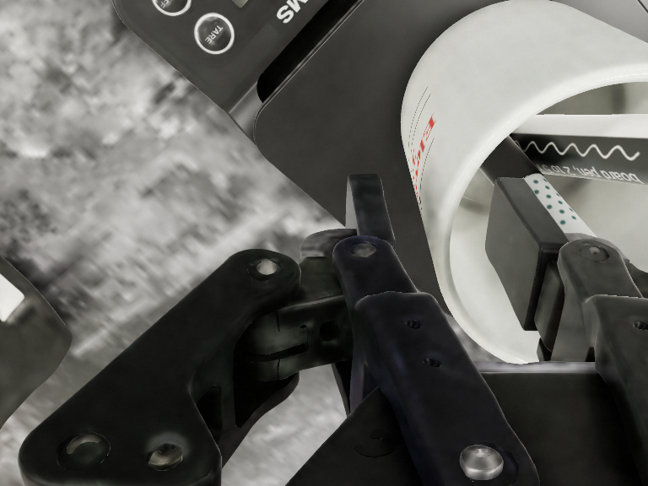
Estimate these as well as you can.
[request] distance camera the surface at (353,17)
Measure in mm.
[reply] approx. 223 mm
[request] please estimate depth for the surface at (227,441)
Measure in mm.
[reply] approx. 111 mm
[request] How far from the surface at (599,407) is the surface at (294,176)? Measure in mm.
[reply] approx. 172 mm
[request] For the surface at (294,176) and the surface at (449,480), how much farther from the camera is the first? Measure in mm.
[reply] approx. 178 mm
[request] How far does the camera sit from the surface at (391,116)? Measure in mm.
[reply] approx. 240 mm
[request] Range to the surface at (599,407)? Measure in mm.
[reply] approx. 94 mm
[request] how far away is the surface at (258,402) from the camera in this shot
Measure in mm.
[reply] approx. 121 mm
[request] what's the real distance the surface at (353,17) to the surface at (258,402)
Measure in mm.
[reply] approx. 148 mm
